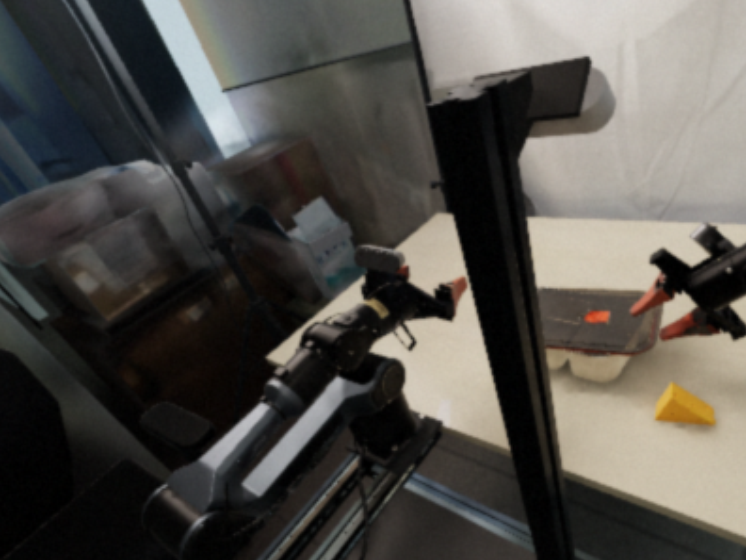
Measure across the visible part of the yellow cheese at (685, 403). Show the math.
Real size ≈ 6.7 cm
Opposite edges: (659, 401), (709, 406)
Size in pixels = √((709 - 659)² + (406 - 401)²) = 50 px
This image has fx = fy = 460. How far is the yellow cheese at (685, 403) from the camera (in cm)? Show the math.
Depth = focal length · real size / size in pixels = 460 · 6.7 / 50 = 61.6 cm
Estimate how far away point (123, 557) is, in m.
1.033
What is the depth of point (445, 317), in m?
0.649
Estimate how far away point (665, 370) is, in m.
0.705
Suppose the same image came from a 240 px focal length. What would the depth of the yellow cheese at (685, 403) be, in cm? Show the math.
Depth = focal length · real size / size in pixels = 240 · 6.7 / 50 = 32.2 cm
